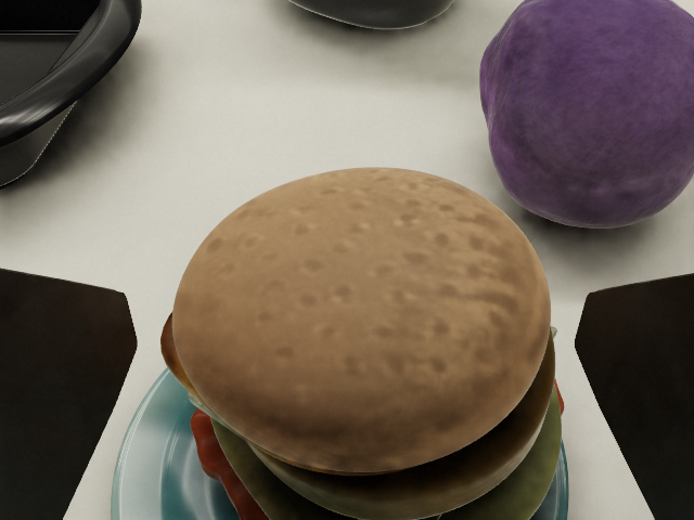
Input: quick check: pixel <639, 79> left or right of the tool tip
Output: right
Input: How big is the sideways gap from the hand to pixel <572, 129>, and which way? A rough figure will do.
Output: right 6 cm
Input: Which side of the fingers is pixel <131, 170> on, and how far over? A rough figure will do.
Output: left 8 cm
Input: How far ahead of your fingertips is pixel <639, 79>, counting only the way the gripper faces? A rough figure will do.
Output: 8 cm
